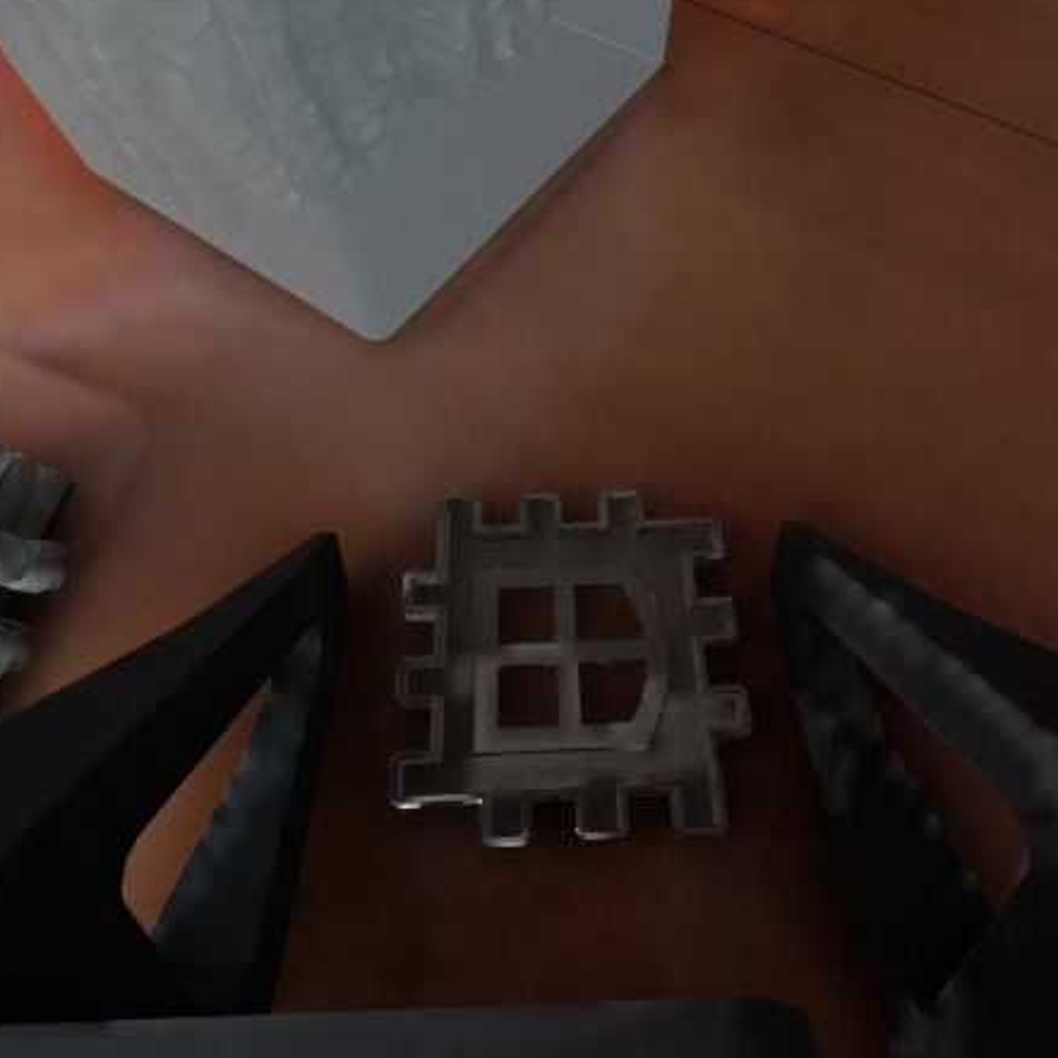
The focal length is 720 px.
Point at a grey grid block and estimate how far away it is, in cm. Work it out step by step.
Position in the image: (600, 761)
Edges: (396, 675), (707, 662)
Span in the image = √((707 - 396)² + (675 - 662)²) = 311 px
True span ≈ 4.9 cm
Depth = focal length · true span / span in the image = 720 · 4.9 / 311 = 11.3 cm
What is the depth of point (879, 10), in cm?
20.2
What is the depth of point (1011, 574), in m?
0.125
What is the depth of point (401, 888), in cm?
10.4
